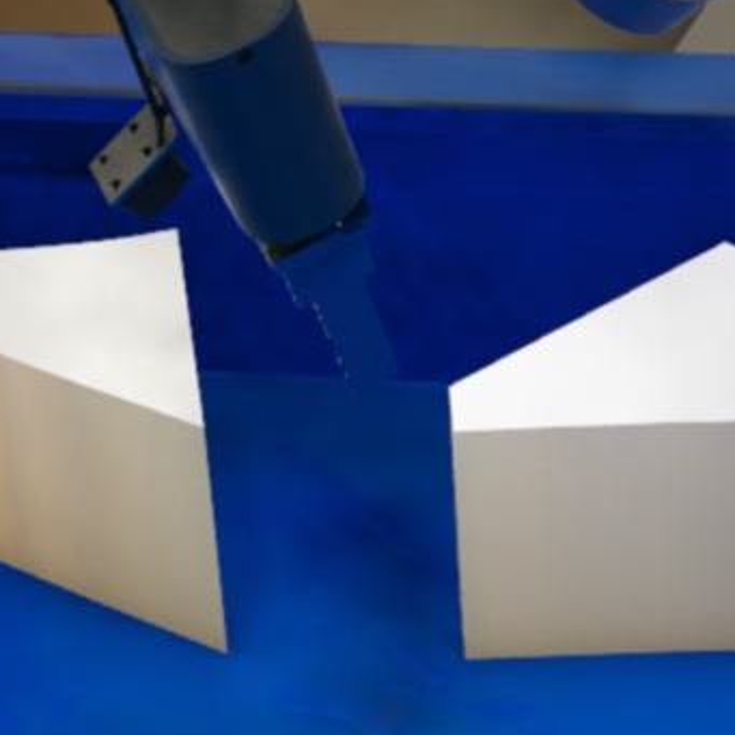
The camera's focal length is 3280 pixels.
- Compute the norm of the vector from the surface at column 164, row 438 to the surface at column 315, row 723.
- 0.12 m
- Tell me the distance from the viewpoint to the surface at column 518, row 643.
- 1.29 m
- What distance is there between the surface at column 518, row 643 and the surface at column 307, row 680?
- 0.08 m
- So how far away from us is the surface at column 160, row 22 in this picture?
- 1.05 m
- How far does the surface at column 583, row 296 lie from the point of view of this shot?
- 1.42 m
